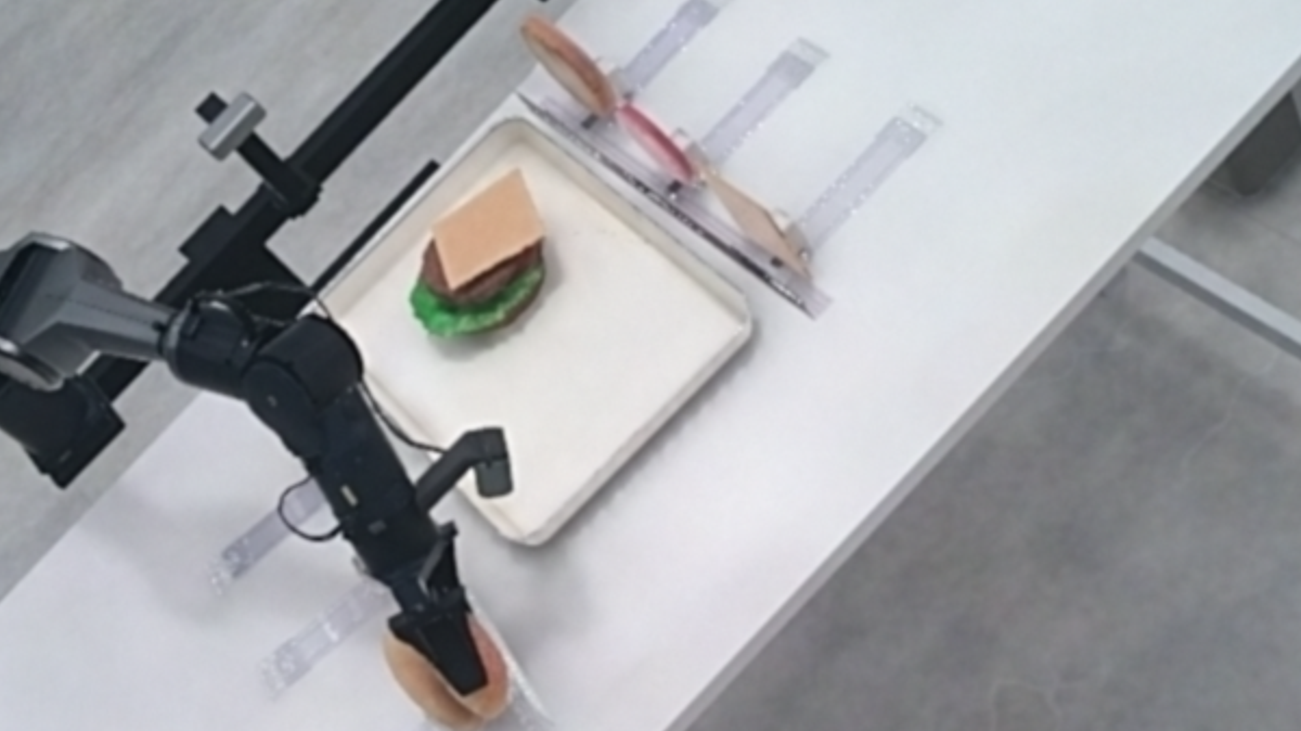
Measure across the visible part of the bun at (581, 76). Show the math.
Real size ~ 9.8 cm
Edge pixels: (525, 19), (613, 108)
Apparent size = sqrt((613 - 525)**2 + (108 - 19)**2) = 125 px
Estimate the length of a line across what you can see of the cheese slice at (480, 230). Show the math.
Real size ~ 8.5 cm
Edge pixels: (440, 254), (533, 200)
Apparent size = sqrt((533 - 440)**2 + (254 - 200)**2) = 108 px
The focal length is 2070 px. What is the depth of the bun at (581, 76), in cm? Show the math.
Distance from the camera = focal length * real size / apparent size = 2070 * 9.8 / 125 = 162.3 cm
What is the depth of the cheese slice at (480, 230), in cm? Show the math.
Distance from the camera = focal length * real size / apparent size = 2070 * 8.5 / 108 = 162.9 cm
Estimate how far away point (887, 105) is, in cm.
157.0
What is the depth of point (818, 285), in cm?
151.9
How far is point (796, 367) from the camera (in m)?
1.492
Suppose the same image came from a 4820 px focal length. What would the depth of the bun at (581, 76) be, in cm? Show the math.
Distance from the camera = focal length * real size / apparent size = 4820 * 9.8 / 125 = 377.9 cm
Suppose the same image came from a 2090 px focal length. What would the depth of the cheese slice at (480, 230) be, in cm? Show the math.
Distance from the camera = focal length * real size / apparent size = 2090 * 8.5 / 108 = 164.5 cm
